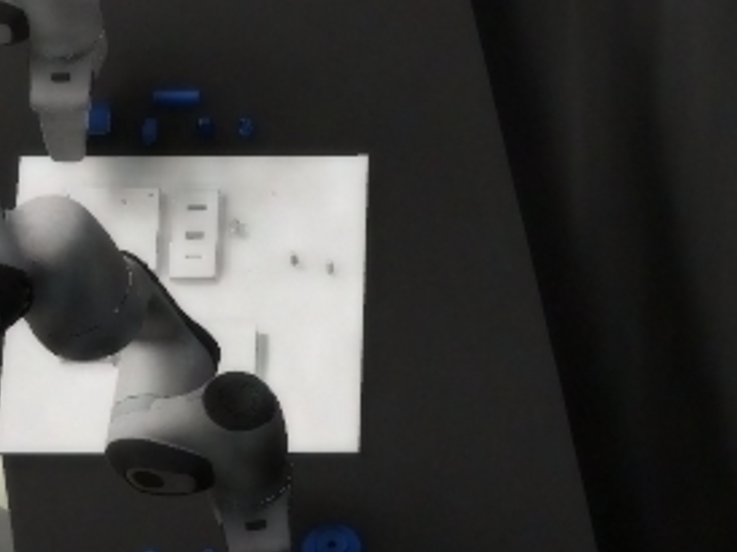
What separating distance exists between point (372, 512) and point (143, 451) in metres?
0.35

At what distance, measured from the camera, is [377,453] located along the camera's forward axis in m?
4.32

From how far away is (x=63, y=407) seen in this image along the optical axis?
14.308 ft

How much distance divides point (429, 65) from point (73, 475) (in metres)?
0.65

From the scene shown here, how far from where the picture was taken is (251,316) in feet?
14.49

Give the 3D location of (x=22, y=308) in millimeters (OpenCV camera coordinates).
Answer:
(-322, 30, 3825)

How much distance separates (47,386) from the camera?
4377 millimetres

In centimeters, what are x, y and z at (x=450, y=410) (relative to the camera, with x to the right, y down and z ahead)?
(8.7, 14.3, 434.6)

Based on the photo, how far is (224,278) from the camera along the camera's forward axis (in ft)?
14.59

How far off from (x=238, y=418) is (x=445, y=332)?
0.47 m

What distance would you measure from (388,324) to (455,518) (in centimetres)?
25.5

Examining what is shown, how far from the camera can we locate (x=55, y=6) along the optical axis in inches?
170.27

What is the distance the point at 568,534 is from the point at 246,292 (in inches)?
18.14

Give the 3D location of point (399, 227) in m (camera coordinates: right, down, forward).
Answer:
(0.034, -0.053, 4.482)

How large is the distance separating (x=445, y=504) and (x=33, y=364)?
0.47 metres

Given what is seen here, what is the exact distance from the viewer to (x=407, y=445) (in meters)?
4.32

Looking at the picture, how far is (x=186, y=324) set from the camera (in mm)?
4077

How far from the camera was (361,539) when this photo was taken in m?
4.26
